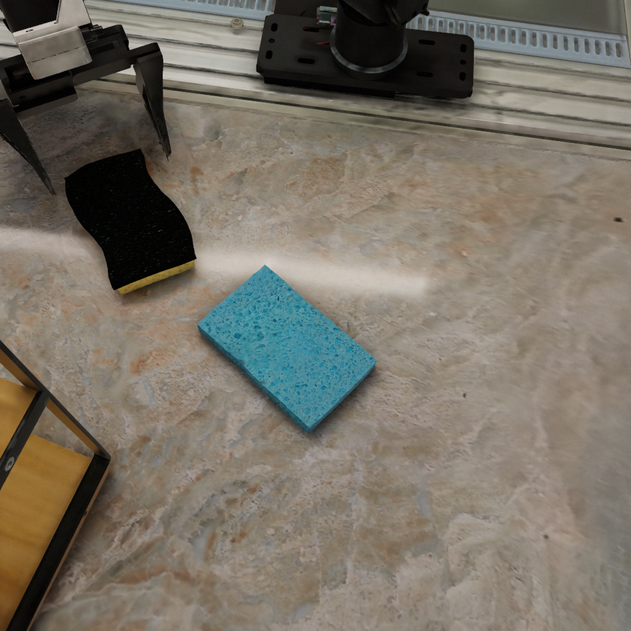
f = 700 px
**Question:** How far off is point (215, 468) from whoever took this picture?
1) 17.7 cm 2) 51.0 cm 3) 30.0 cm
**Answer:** 2) 51.0 cm

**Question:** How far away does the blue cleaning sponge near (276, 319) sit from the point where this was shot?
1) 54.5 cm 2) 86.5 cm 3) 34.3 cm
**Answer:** 1) 54.5 cm

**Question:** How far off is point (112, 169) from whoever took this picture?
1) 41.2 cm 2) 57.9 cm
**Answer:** 2) 57.9 cm

